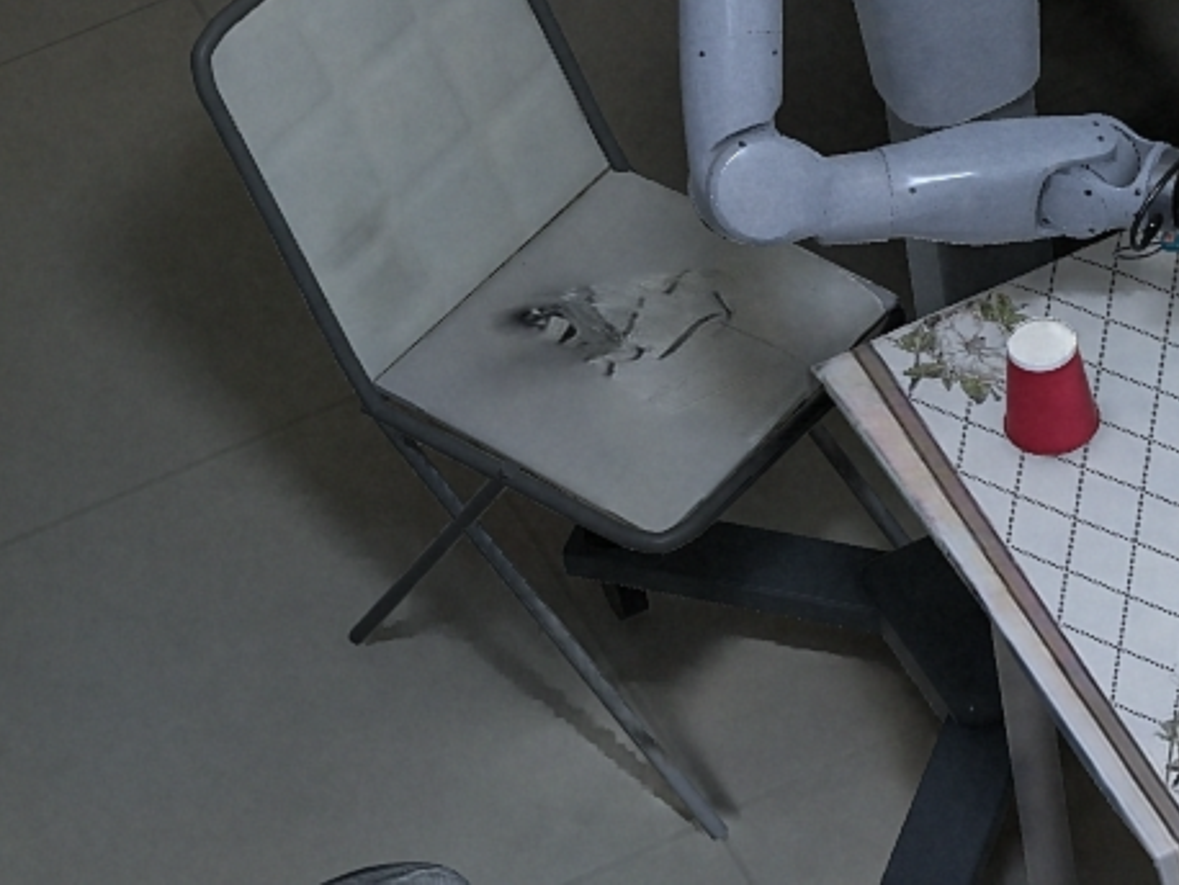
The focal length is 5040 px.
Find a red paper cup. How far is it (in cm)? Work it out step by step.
Location: (1043, 364)
Endpoints: (1051, 317), (1051, 455)
Span in pixels = 455 - 317 = 138 px
Physical span ~ 12.8 cm
Distance = focal length * physical span / span in pixels = 5040 * 12.8 / 138 = 467.5 cm
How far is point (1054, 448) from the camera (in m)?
4.599
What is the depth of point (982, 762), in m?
5.143
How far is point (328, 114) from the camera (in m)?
5.104
